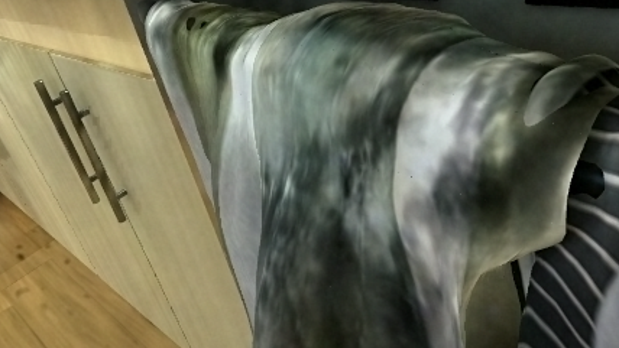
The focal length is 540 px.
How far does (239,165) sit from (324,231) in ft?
0.196

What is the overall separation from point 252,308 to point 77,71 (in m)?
0.529

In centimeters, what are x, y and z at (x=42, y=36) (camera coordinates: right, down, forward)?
(-34.1, -17.5, 67.1)

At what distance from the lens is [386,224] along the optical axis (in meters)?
0.127

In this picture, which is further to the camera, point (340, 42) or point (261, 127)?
point (261, 127)

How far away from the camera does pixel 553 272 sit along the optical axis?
10.4 centimetres

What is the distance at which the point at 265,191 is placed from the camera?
152 millimetres

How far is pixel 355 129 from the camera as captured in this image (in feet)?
0.416

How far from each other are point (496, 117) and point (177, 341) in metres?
1.040

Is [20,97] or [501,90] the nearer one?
[501,90]

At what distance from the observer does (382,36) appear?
129 mm

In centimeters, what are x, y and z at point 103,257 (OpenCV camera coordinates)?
(-42.9, 17.4, 112.4)

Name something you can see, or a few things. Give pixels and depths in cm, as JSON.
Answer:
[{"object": "grey green towel", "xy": [434, 159], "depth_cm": 11.5}]

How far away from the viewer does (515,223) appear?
0.106m

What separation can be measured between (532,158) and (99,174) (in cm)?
69.9

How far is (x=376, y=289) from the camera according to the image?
13.2 cm

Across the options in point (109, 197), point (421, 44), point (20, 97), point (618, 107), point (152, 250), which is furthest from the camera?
point (20, 97)

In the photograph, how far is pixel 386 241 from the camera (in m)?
0.128
